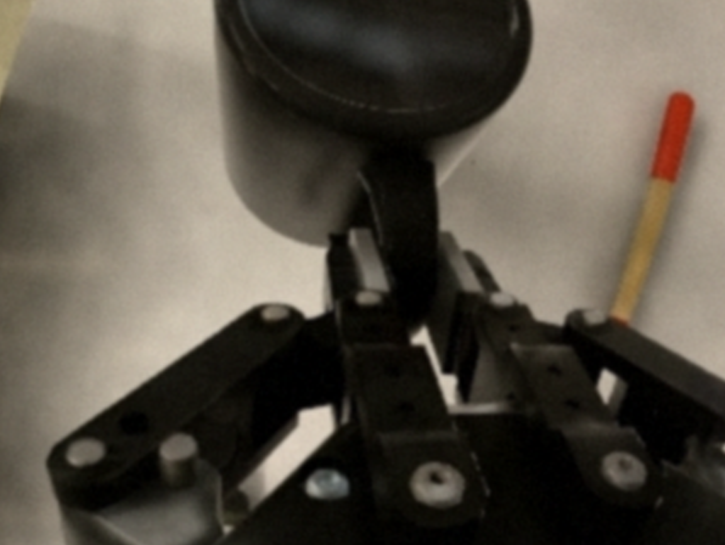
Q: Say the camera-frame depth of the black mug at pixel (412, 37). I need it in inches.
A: 5.9 inches
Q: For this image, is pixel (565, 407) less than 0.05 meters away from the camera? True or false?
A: False
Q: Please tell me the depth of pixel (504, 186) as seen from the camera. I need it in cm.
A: 30.7 centimeters
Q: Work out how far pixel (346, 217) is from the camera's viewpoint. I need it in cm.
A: 19.6 centimeters
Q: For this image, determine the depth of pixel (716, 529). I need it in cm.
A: 8.0 centimeters
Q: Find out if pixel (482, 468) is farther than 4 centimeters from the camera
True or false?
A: True
